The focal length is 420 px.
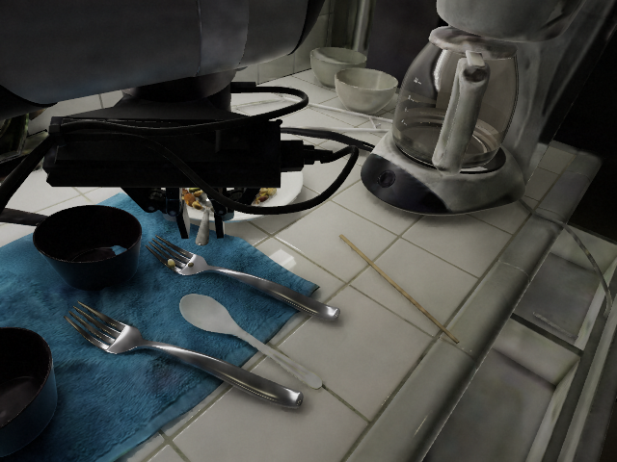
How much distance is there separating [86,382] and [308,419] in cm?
17.6

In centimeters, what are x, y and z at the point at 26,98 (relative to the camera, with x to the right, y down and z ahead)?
(-10.0, -4.7, 14.9)

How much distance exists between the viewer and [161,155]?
23.8cm

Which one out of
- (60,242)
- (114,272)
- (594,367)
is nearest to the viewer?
(114,272)

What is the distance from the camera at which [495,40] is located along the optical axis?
480 mm

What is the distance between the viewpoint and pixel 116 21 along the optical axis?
5.33 inches

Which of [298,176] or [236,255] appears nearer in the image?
[236,255]

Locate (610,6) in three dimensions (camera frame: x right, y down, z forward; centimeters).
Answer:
(31.6, -23.5, 43.8)

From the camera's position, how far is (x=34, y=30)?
127 millimetres

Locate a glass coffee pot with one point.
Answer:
(468, 92)

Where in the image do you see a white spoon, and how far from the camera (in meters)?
[206,320], 0.385 meters

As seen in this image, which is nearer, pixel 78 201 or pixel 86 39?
pixel 86 39

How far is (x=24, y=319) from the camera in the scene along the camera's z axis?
0.368 metres

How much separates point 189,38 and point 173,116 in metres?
0.107

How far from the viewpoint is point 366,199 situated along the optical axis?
573 millimetres

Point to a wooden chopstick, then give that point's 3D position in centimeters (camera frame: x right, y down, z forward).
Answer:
(425, 313), at (11.6, 8.2, 41.5)

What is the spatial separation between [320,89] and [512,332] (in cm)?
60.3

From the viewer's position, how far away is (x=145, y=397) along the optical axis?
0.319 metres

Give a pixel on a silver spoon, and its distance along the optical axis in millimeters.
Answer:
(201, 239), 433 millimeters

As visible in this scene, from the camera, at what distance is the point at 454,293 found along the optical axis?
44.5 cm

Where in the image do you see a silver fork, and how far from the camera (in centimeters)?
(258, 386), 33.2 centimeters

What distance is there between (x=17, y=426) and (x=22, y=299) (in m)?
0.159
